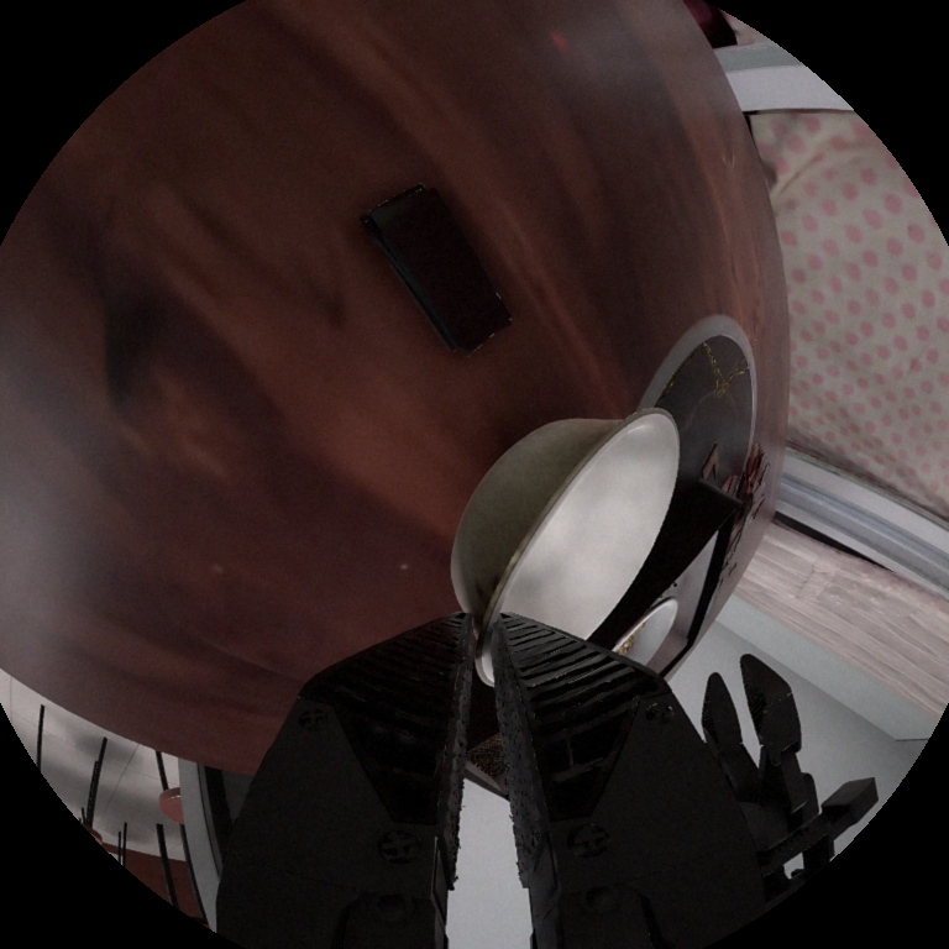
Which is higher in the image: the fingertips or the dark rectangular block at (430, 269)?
the dark rectangular block at (430, 269)
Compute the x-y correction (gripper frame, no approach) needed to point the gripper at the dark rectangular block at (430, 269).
1.5 cm to the left and 10.3 cm up
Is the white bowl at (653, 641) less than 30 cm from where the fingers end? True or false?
true
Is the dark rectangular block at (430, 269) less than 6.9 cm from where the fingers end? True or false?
false
